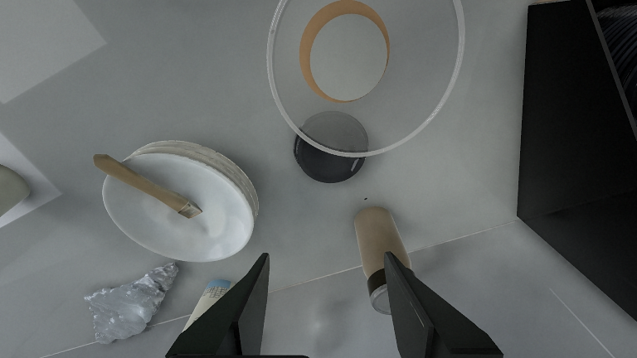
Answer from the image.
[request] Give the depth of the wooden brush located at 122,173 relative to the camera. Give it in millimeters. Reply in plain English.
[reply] The wooden brush located at 122,173 is at a depth of 218mm.
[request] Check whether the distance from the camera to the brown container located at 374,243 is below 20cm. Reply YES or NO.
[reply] NO
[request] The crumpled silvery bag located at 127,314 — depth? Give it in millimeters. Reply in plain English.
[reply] The estimated depth of the crumpled silvery bag located at 127,314 from the camera is 449mm.
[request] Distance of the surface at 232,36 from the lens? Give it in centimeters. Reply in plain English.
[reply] The depth of the surface at 232,36 is 21.4cm.
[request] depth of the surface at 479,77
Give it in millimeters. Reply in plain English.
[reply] The distance between the lens and the surface at 479,77 is 236mm.
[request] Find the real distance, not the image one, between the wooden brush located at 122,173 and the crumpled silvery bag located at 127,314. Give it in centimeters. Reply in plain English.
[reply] The distance from the wooden brush located at 122,173 to the crumpled silvery bag located at 127,314 is 40.5cm.
